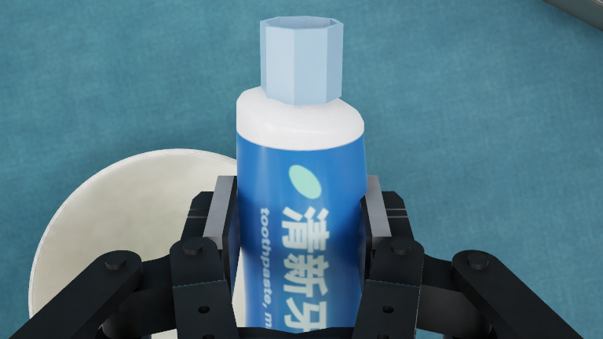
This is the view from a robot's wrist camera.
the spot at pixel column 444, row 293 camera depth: 165 mm
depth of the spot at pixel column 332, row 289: 202 mm
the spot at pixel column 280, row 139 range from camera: 180 mm
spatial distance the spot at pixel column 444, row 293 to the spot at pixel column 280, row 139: 57 mm
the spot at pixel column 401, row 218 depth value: 193 mm
